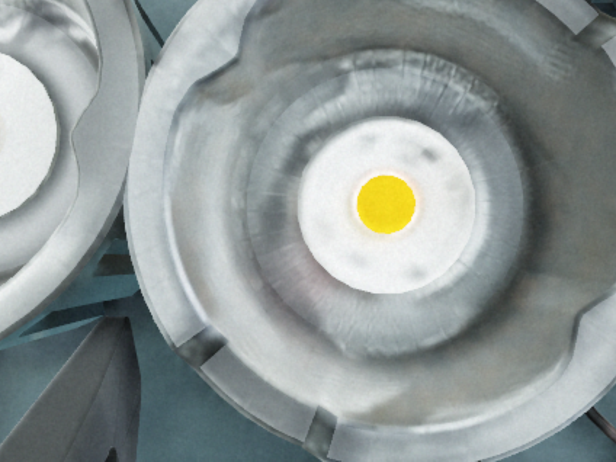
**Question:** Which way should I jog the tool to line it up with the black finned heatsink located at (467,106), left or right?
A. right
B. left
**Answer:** A

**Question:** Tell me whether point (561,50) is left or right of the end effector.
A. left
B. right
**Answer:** B

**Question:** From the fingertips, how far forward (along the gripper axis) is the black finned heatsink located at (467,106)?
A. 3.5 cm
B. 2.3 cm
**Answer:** A

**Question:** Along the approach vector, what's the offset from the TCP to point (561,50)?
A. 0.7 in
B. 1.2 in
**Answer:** A

